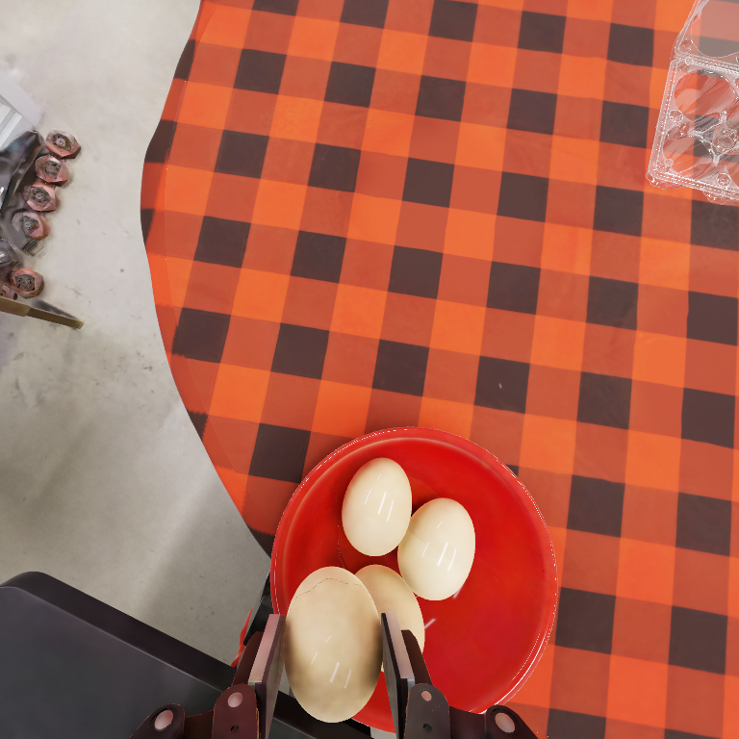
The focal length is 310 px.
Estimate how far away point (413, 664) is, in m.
0.114
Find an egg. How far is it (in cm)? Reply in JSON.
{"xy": [335, 646], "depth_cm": 11.7}
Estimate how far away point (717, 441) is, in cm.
23.7
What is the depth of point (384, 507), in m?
0.185
